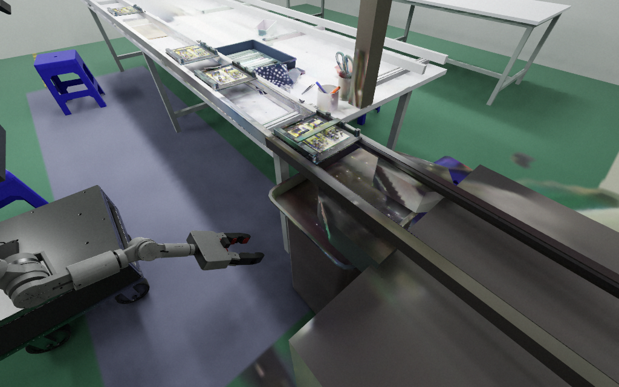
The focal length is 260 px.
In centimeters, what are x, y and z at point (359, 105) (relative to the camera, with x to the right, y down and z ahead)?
(20.8, -36.7, 108.0)

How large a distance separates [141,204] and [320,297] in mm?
1373

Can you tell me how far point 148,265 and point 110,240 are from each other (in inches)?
16.50

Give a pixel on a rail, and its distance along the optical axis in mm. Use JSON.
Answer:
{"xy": [275, 90], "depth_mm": 1070}

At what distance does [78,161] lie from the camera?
2.00 meters

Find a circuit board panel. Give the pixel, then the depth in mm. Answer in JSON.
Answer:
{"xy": [198, 51], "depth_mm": 1319}

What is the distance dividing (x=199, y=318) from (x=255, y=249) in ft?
1.40

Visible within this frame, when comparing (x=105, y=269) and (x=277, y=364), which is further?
(x=277, y=364)

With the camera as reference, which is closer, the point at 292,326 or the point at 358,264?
the point at 358,264

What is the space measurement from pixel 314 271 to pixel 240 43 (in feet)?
4.45

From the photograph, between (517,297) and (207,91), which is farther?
(207,91)

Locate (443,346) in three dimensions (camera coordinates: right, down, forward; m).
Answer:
(0.239, 0.274, 0.462)

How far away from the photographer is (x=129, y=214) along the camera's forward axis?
1.64 metres

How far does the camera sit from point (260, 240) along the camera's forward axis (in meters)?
1.52

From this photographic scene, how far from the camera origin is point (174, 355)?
1116 mm

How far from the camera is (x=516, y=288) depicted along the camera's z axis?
0.54 m

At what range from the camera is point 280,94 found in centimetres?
105.7

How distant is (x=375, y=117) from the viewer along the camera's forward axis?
2.49 meters

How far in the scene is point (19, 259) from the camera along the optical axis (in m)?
0.70
